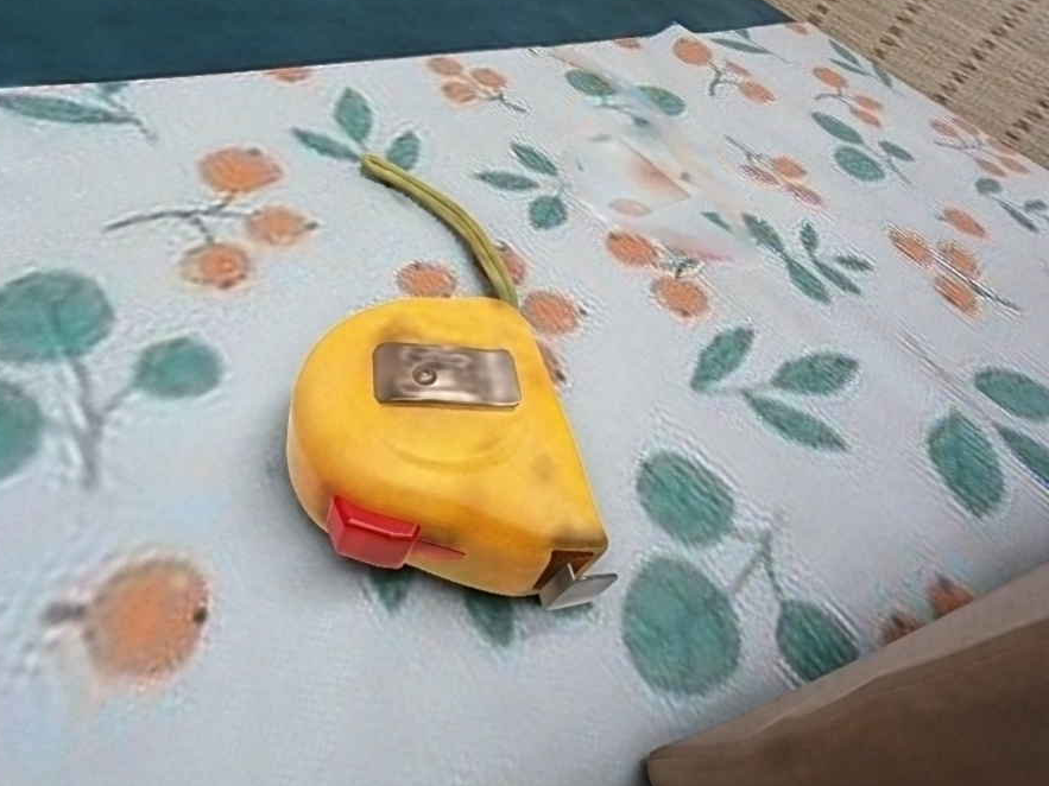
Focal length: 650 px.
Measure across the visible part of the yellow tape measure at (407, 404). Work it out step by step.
Actual span ≈ 6.9 cm
Edges: (286, 452), (540, 352)
Span in pixels = √((540 − 286)² + (452 − 352)²) = 273 px
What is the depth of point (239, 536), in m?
0.16
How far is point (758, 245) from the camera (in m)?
0.30
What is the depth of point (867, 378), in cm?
25.3
